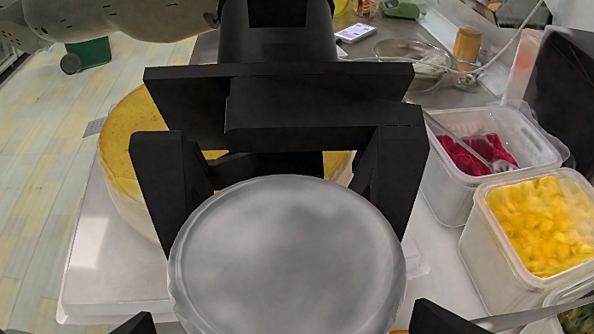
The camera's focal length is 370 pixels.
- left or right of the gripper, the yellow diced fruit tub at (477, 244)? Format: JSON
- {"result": "right"}
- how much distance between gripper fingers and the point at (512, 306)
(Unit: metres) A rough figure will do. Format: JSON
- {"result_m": 0.37}
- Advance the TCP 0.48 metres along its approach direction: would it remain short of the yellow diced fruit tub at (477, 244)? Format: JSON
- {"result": false}
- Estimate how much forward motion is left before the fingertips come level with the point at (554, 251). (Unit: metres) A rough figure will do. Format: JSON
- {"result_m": 0.20}
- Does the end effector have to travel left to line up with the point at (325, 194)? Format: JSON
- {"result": false}
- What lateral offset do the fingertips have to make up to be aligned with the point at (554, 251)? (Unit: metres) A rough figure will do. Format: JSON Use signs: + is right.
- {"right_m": 0.33}
